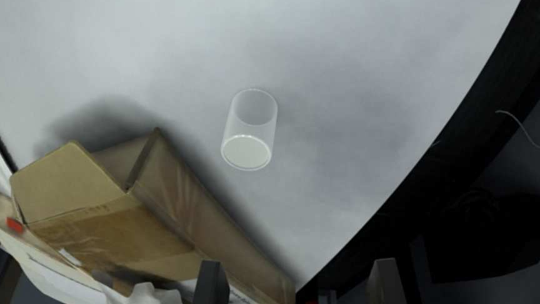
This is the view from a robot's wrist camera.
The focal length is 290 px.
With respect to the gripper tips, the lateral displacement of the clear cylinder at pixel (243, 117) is 24 millimeters to the left.
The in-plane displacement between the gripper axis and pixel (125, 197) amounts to 84 millimeters to the left and 5 millimeters up.
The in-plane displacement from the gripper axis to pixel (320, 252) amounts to 23 millimeters to the right and 128 millimeters down.
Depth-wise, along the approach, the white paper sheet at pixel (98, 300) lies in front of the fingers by 95 millimeters.
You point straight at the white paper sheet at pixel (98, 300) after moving 312 millimeters to the left and 308 millimeters down.
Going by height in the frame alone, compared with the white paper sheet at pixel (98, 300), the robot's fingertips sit higher.
